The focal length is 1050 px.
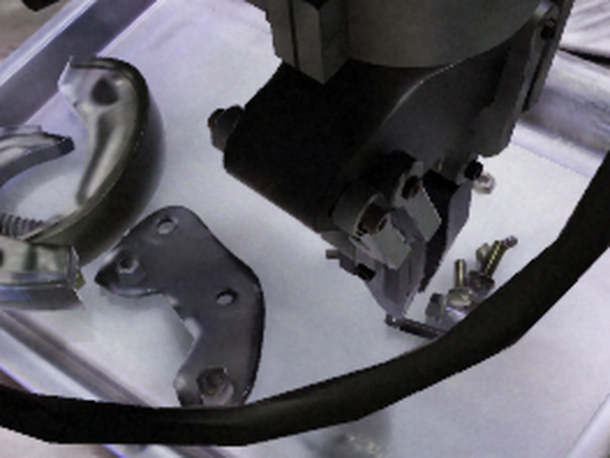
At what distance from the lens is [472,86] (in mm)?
229

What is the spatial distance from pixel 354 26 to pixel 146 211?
9.28 inches

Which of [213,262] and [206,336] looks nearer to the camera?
[206,336]

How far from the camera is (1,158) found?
40.5cm

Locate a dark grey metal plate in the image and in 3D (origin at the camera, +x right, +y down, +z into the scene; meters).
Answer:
[144,264], at (-0.057, 0.013, 0.382)

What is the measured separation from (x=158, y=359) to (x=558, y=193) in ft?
0.51

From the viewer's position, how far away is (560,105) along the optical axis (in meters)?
0.39

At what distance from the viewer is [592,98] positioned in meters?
0.38

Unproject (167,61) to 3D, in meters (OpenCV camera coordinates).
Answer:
(-0.058, -0.071, 0.454)

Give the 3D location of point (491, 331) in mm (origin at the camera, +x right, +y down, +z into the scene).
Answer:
(22, 12, 124)

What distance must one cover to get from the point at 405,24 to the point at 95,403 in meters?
0.08

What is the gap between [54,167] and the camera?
42.8 cm

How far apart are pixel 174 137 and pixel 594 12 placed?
0.593 ft

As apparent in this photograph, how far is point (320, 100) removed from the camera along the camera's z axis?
197 mm

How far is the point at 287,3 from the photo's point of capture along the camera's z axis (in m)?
0.17

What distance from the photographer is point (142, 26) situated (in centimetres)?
47.1
